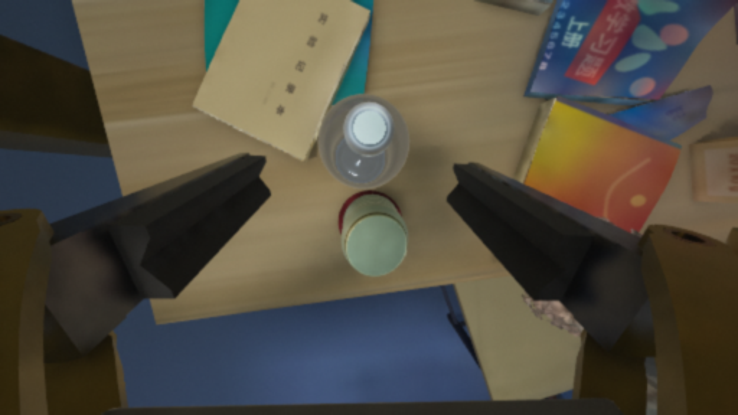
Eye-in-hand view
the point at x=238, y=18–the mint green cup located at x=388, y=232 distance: 29.5 centimetres.
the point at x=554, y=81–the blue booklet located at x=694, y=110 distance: 20.3 centimetres.
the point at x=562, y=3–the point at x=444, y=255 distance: 35.7 centimetres.
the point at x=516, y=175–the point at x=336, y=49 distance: 29.2 centimetres.
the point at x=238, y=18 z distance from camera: 26.2 centimetres.
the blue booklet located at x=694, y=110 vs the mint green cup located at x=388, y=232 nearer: The mint green cup.
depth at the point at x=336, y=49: 27.1 centimetres.
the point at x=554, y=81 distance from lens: 30.2 centimetres.
